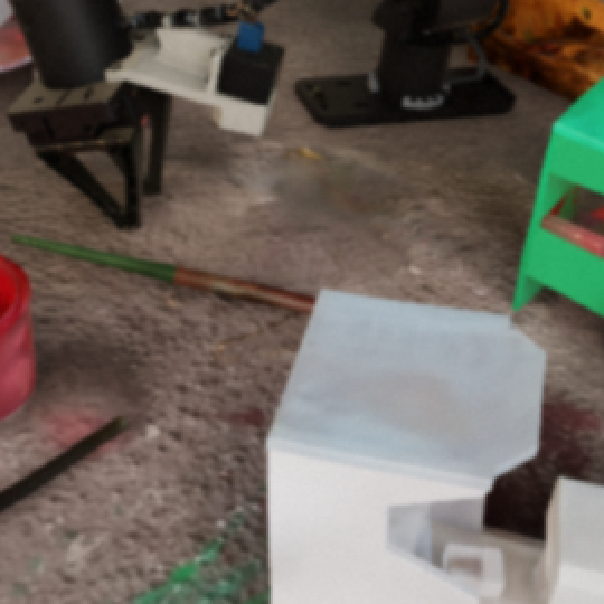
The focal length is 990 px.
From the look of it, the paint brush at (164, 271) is 65 cm from the camera.
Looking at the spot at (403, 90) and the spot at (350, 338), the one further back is the spot at (403, 90).
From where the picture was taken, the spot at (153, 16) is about 54 cm away.
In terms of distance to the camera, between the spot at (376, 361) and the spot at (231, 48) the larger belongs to the spot at (231, 48).
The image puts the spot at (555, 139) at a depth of 58 cm.
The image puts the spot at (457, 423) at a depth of 36 cm.
